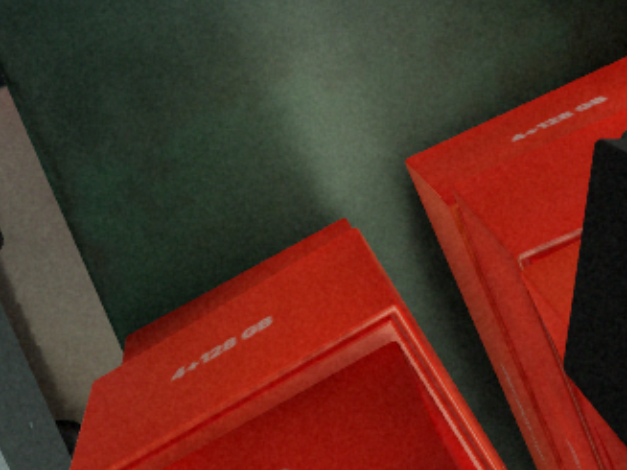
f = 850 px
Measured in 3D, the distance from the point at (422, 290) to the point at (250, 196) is 0.07 metres.
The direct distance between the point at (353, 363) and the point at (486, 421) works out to 0.16 metres.
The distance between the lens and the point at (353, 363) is 0.19 metres.
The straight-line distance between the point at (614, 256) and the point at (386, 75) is 0.20 metres.
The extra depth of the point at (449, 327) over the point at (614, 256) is 0.23 metres.
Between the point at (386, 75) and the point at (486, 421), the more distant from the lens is the point at (486, 421).
